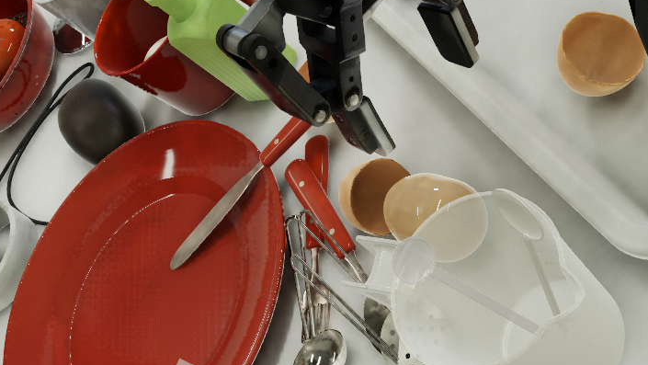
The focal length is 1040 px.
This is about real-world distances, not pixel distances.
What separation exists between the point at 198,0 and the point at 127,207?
175 millimetres

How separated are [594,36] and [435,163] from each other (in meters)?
0.12

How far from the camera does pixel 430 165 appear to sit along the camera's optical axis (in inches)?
23.92

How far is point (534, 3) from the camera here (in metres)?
0.61

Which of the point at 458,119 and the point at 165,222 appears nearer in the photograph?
the point at 458,119

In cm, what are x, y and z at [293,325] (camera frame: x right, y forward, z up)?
(-1.8, 61.9, -8.5)

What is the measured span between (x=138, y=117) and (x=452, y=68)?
0.30 meters

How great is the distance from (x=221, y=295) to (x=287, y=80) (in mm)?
256

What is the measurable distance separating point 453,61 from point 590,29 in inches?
3.26

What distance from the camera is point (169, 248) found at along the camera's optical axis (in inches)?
27.93

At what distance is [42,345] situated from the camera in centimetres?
73.7

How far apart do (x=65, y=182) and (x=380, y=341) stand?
369mm

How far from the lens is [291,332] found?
0.62m

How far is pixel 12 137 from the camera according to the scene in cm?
91.3

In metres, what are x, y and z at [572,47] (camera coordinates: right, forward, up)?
(0.131, 0.553, 0.071)

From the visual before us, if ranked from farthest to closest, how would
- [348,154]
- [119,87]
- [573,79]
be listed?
[119,87] > [348,154] > [573,79]

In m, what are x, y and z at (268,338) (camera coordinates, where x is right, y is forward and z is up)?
(-0.033, 0.626, -0.094)

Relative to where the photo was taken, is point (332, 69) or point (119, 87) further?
point (119, 87)

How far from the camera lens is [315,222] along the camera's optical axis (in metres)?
0.62

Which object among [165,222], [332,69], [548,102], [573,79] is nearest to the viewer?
[332,69]

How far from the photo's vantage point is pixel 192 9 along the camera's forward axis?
2.158ft

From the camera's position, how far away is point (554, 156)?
52.0 cm

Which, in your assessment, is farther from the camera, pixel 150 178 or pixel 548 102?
pixel 150 178
